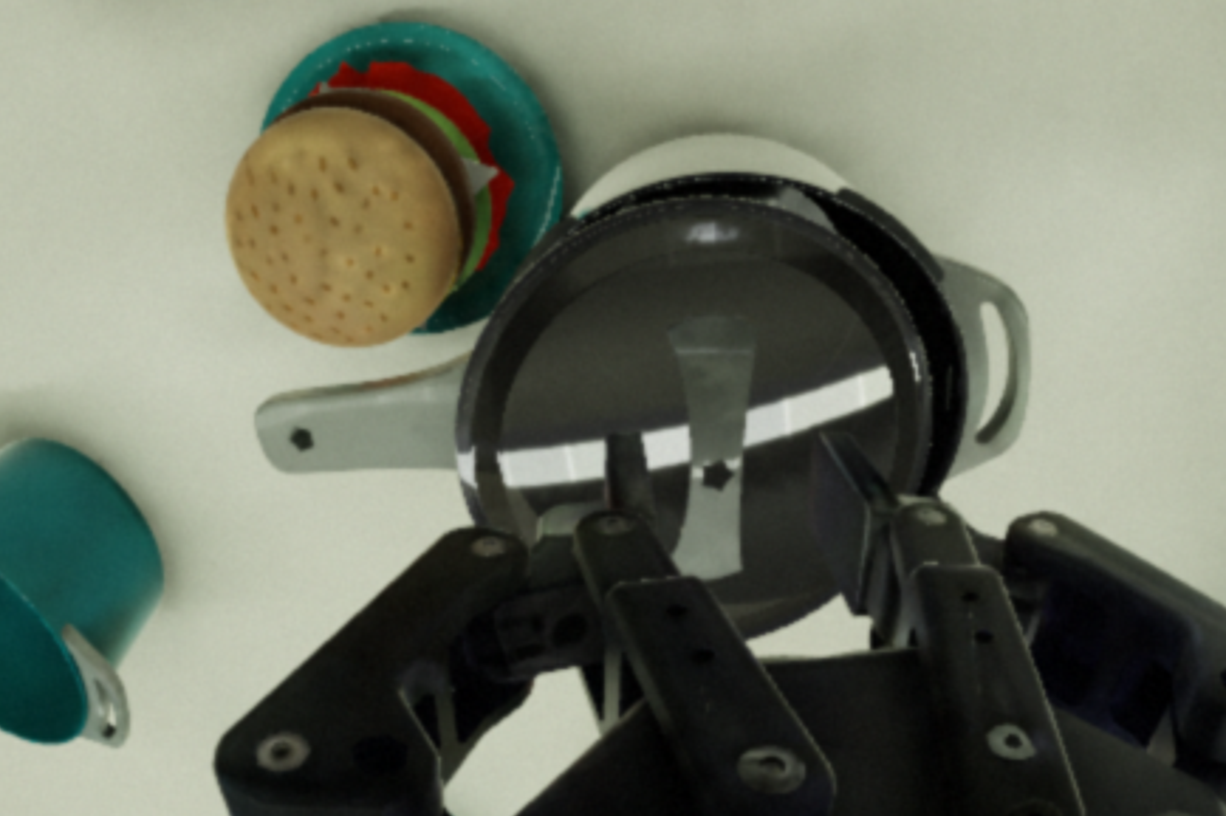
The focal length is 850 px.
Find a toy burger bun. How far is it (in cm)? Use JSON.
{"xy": [365, 272], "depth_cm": 20.2}
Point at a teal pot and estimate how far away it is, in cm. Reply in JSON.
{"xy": [4, 631], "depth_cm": 33.7}
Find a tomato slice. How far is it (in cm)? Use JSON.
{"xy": [456, 103], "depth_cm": 22.6}
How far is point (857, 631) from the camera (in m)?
0.319
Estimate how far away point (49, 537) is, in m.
0.281
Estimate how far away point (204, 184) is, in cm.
27.1
